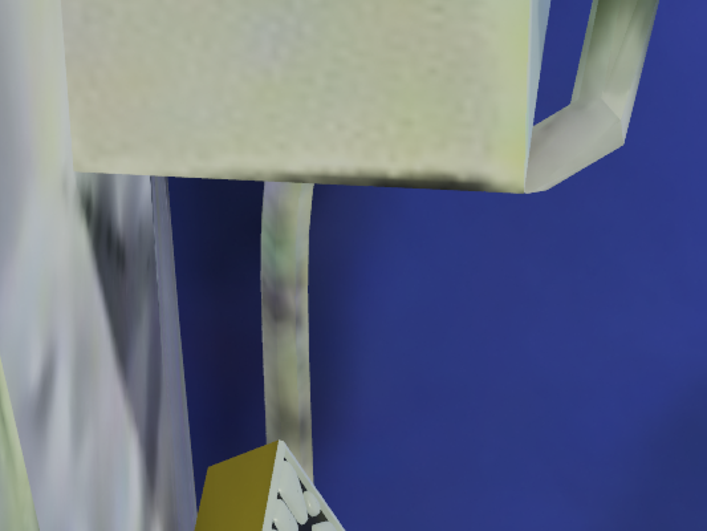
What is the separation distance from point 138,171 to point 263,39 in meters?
0.03

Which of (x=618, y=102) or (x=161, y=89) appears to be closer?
(x=161, y=89)

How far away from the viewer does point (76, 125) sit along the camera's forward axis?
0.32 meters

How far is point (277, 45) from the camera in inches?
12.10

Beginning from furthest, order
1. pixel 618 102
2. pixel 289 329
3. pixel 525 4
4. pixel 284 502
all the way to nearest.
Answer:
pixel 289 329 → pixel 284 502 → pixel 618 102 → pixel 525 4

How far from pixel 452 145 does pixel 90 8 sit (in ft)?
0.15

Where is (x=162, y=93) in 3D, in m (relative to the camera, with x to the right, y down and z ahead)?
(-0.024, -0.021, 0.313)

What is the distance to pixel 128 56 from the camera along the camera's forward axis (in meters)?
0.31

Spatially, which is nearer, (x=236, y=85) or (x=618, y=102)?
(x=236, y=85)

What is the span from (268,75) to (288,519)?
13.0 cm

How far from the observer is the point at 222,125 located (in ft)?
1.03

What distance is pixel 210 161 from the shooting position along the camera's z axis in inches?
12.50

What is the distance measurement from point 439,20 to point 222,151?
0.03m

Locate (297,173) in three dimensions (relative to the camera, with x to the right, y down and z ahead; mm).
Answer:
(-7, -12, 316)

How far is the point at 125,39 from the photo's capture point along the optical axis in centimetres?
31.0

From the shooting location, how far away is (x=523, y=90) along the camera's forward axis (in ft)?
1.00

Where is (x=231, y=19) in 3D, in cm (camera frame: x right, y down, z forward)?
(-1.5, -3.0, 30.6)

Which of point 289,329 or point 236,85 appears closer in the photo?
point 236,85

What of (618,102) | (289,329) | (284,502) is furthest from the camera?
(289,329)

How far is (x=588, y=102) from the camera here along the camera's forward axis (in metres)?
0.34

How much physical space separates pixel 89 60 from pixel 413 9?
0.136 feet

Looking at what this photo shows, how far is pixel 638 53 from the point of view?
1.107ft

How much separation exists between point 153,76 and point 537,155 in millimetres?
65
